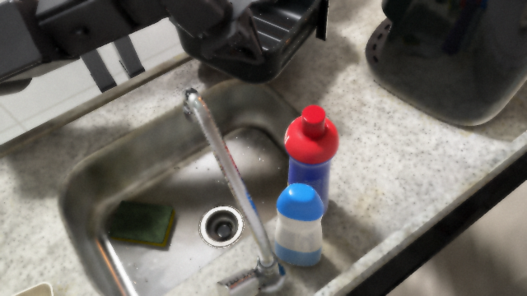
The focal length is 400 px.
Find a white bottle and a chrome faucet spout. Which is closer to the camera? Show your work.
White bottle: pixel (295, 239), depth: about 48.7 cm
Chrome faucet spout: pixel (250, 213), depth: about 42.7 cm
Depths: 42.7 < 48.7
Closer: chrome faucet spout
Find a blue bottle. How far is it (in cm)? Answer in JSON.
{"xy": [310, 165], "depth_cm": 46.0}
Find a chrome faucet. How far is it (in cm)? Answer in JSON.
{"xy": [271, 282], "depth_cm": 54.6}
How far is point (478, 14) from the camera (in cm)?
53.4
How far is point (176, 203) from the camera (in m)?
0.800
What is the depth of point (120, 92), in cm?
76.7
